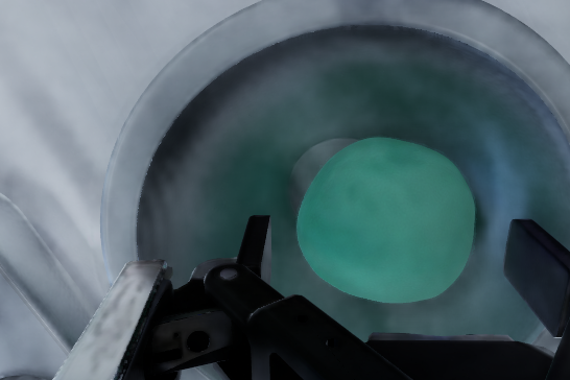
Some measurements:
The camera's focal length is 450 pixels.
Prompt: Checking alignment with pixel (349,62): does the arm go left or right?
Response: left

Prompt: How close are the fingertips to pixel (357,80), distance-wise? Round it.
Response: 6 centimeters

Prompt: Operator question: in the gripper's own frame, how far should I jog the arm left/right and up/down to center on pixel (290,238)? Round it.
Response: left: 4 centimeters and down: 2 centimeters

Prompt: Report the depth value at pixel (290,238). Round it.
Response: 21 centimeters

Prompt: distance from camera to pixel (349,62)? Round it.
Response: 16 centimeters

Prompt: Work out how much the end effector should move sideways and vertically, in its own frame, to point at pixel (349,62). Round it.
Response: left: 1 centimeter, up: 6 centimeters

